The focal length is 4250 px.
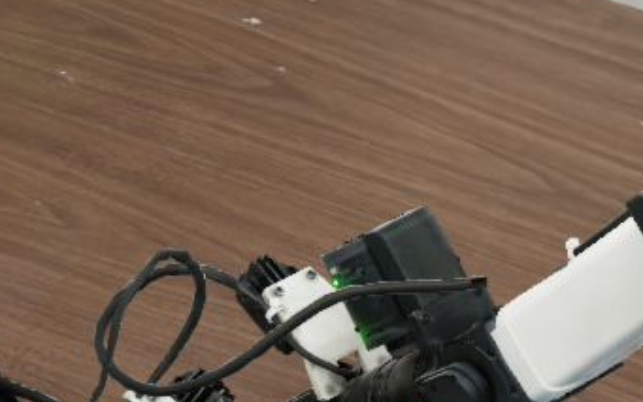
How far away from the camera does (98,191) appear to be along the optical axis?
8.871ft

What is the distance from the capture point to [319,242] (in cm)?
267.5

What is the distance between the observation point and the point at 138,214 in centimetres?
268.8

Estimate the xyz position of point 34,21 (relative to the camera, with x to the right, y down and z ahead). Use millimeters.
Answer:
(-191, -120, 2844)

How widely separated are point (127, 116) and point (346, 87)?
0.149m

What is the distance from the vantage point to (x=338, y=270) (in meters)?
2.299

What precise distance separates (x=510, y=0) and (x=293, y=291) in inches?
21.90

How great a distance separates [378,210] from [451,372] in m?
0.487

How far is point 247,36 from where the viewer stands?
111.98 inches

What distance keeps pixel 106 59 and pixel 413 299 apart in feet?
1.946

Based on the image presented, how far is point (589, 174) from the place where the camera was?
9.008ft

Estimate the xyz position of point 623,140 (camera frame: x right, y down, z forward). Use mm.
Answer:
(197, -39, 2777)

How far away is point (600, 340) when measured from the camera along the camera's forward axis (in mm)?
2153

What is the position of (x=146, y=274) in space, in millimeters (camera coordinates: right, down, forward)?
(-94, 39, 2274)

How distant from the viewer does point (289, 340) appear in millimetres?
2368

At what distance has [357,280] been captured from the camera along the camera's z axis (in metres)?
2.293

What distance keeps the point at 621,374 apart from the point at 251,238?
256mm
